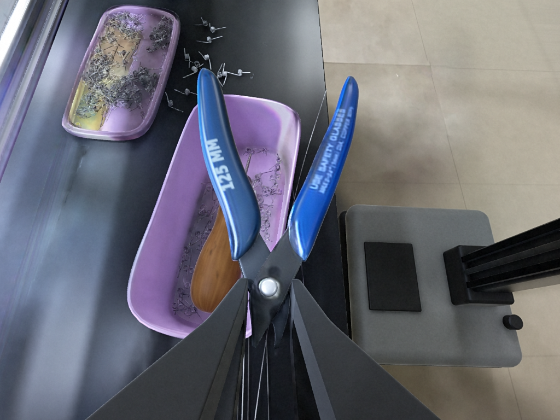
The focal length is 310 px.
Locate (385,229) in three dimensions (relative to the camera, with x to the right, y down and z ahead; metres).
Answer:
(0.330, 0.061, 0.955)

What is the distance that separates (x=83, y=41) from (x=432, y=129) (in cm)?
138.1

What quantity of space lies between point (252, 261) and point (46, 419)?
160 millimetres

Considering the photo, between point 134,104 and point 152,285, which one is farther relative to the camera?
point 134,104

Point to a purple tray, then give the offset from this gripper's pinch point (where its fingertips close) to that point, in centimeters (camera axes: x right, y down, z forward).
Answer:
[114, 63], offset (-13.7, -15.6, 14.1)

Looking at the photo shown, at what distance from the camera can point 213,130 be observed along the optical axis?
13.5cm

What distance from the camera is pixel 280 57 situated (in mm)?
280

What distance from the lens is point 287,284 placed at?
114 millimetres

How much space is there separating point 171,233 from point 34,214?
10.8 centimetres

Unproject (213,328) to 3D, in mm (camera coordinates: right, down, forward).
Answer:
(-16, 29, 76)

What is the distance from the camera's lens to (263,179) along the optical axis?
0.744 ft

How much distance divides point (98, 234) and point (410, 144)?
1.330m

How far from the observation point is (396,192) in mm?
1220

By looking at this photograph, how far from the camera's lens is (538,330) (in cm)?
104.9

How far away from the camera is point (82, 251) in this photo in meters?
0.204

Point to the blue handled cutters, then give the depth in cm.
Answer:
(274, 264), 11.6 cm

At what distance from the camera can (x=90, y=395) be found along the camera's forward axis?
0.174m

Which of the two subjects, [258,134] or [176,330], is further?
[258,134]

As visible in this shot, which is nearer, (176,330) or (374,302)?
(176,330)
